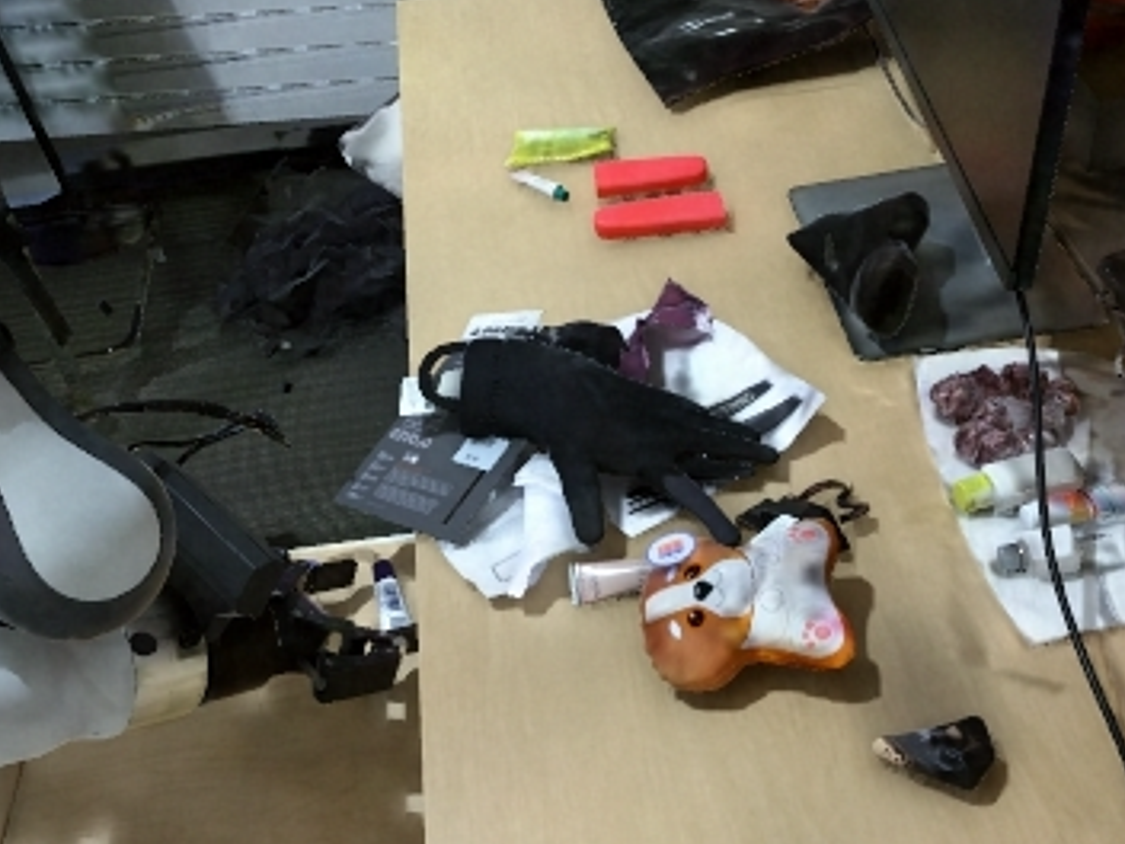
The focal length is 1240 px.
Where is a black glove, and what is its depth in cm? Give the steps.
Pixel: (538, 375)
Endpoints: (418, 373), (722, 510)
Apparent span = √((722 - 418)² + (510 - 373)²) = 333 px
Real span ≈ 24.9 cm
Depth = focal length · real span / apparent span = 1240 · 24.9 / 333 = 92.7 cm
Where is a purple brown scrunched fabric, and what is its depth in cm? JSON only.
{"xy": [982, 423], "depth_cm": 89.2}
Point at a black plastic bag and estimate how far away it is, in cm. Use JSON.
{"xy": [675, 4], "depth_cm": 136.5}
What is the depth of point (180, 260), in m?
2.448
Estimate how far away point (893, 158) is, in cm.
116.8
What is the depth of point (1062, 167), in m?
1.119
